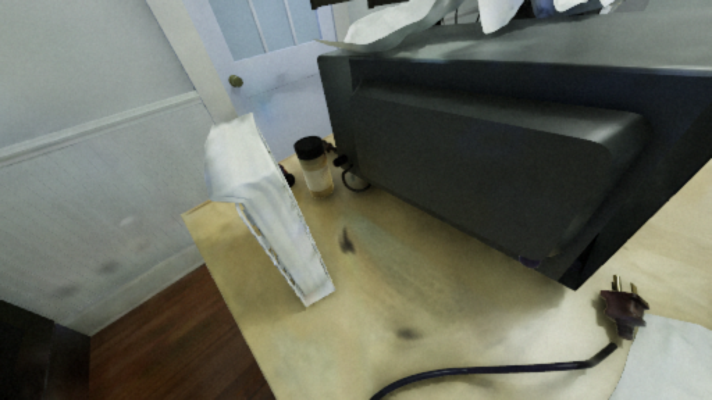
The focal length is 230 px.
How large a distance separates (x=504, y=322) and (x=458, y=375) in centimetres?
6.9

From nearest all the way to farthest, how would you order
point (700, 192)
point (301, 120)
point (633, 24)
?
point (633, 24) → point (700, 192) → point (301, 120)

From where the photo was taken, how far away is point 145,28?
0.937 m

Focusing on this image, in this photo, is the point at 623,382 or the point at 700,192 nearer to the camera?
the point at 623,382

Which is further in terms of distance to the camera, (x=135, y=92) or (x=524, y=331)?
(x=135, y=92)

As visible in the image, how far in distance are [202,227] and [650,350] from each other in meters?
0.559

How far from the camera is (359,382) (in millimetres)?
203

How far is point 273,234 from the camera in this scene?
19.5cm

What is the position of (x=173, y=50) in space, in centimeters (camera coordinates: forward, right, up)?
(101.7, -82.3, 67.3)

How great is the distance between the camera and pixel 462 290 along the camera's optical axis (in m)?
0.250

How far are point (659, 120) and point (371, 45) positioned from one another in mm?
224

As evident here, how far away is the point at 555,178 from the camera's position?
0.154 m

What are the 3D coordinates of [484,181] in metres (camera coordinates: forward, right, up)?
(0.194, 0.111, 0.016)

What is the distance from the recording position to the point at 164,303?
130.6 cm

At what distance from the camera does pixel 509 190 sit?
0.599 feet

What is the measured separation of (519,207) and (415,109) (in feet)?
0.400

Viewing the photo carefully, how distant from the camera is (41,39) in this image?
30.94 inches

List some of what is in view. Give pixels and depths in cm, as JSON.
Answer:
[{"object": "spice jar", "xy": [319, 177], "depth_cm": 37.3}, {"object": "white towel", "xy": [399, 18], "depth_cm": 28.8}, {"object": "power cord", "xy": [622, 307], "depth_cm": 20.0}, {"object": "black toaster oven", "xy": [555, 164], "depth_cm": 15.0}]
